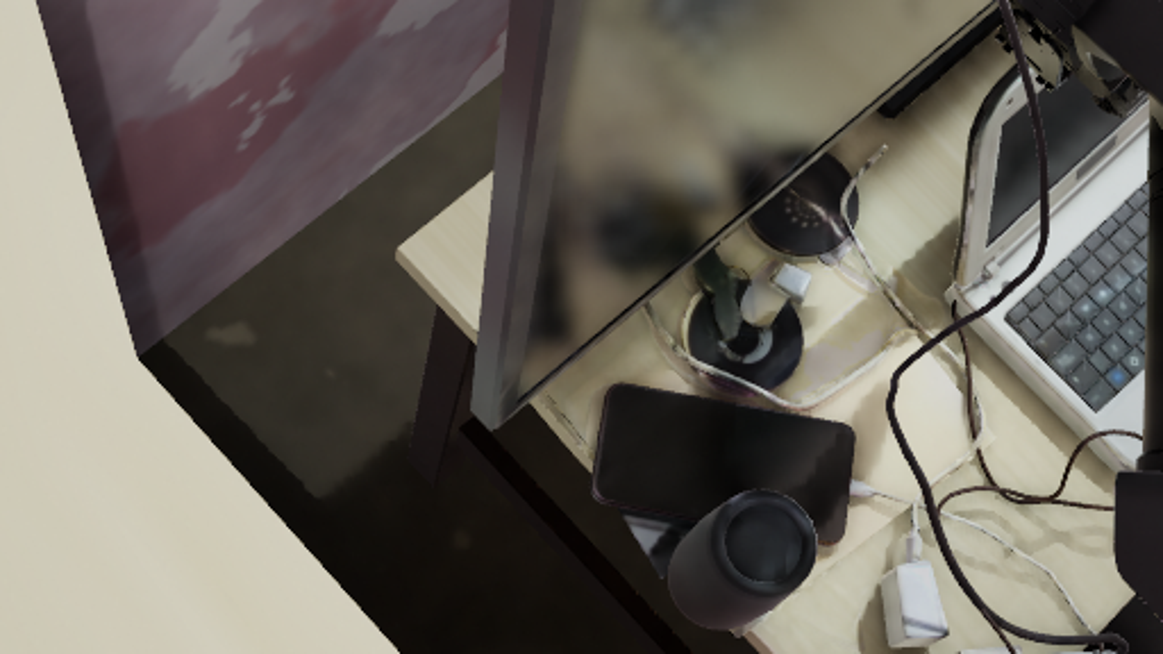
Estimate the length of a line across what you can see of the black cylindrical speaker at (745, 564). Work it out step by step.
Real size: about 6.7 cm
Endpoints: (704, 516), (779, 604)
Apparent size = sqrt((779 - 704)^2 + (604 - 516)^2) = 116 px
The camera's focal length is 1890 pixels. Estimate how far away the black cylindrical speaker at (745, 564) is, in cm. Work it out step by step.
Distance from the camera = focal length * real size / apparent size = 1890 * 6.7 / 116 = 109.2 cm
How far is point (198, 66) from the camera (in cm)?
137.4
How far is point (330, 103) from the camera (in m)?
1.634
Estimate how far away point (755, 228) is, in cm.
129.1
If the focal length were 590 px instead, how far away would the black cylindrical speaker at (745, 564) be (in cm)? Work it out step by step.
Distance from the camera = focal length * real size / apparent size = 590 * 6.7 / 116 = 34.1 cm
